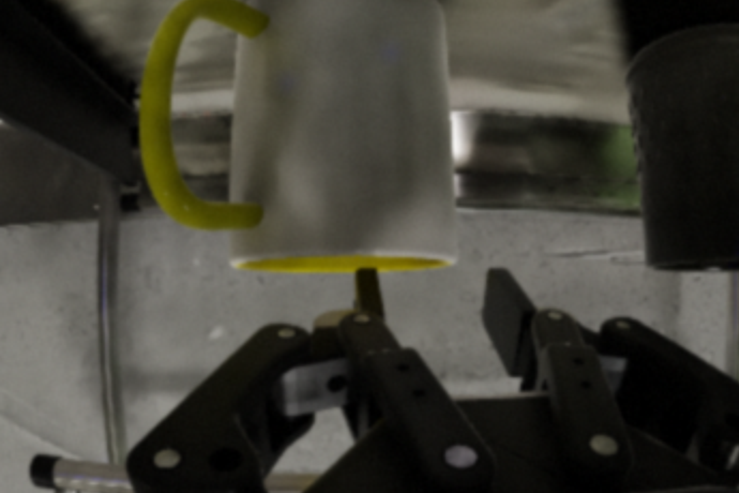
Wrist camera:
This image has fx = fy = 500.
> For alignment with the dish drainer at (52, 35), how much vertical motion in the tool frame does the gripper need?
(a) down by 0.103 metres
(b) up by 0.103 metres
b
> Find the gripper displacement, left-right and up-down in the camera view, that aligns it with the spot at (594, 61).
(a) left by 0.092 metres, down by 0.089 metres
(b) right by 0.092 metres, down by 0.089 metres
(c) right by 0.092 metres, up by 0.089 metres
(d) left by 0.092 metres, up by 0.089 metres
c
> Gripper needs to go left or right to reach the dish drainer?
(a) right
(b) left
b
